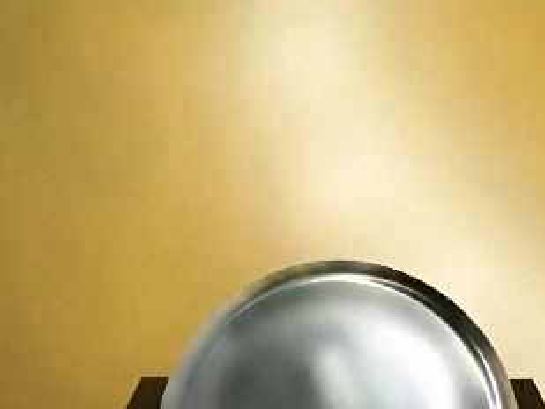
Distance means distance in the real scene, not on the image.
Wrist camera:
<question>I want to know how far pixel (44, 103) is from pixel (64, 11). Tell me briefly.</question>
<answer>30mm</answer>
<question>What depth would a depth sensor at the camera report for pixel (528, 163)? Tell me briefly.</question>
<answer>Roughly 253mm.</answer>
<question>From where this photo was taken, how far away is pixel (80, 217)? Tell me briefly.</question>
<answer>It's roughly 250mm from the lens.</answer>
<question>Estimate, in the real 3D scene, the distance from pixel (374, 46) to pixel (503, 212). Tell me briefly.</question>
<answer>Approximately 62mm.</answer>
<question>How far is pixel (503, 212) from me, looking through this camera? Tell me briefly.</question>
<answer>248mm, roughly.</answer>
